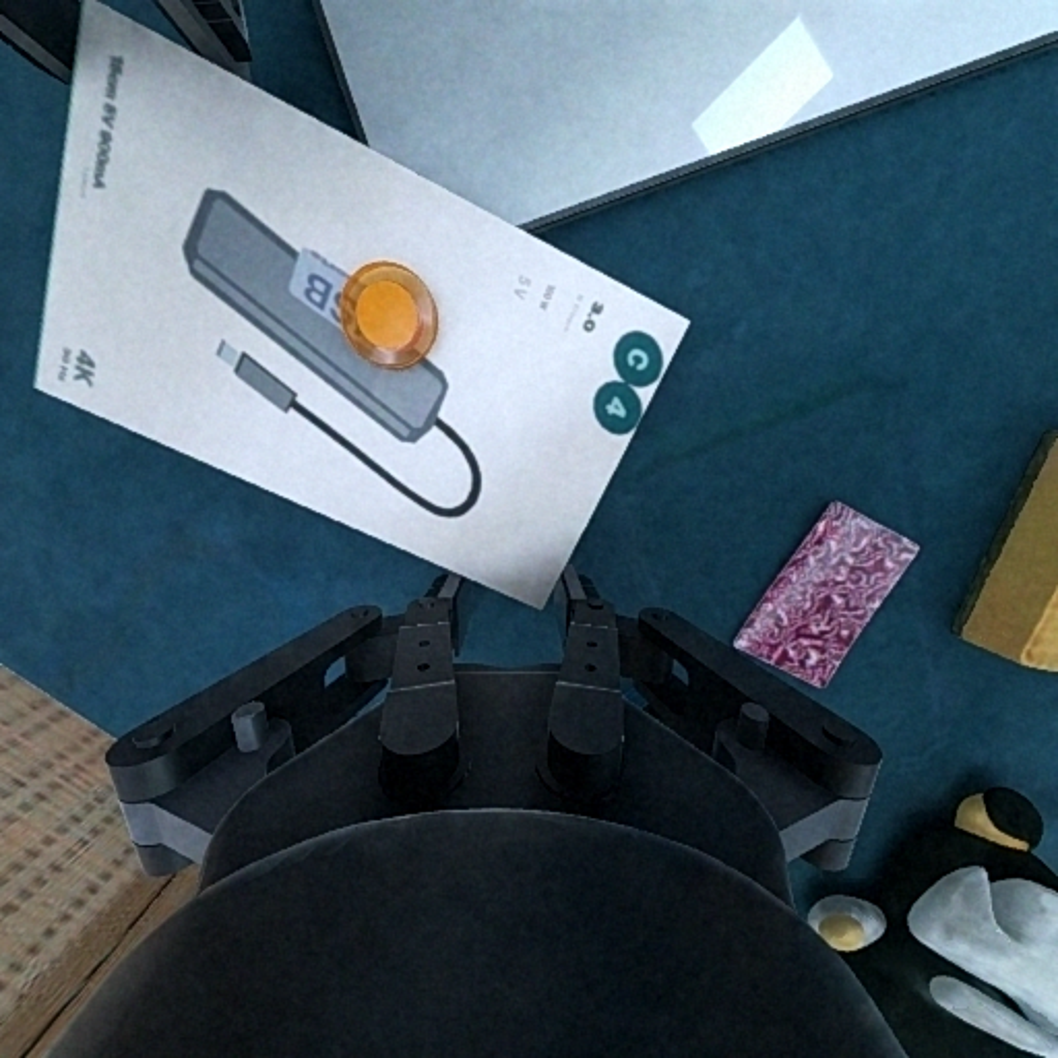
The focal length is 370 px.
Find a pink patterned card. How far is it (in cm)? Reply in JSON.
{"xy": [823, 633], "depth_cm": 19.4}
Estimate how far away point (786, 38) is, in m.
0.137
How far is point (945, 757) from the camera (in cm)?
21.3
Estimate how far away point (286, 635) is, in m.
0.199
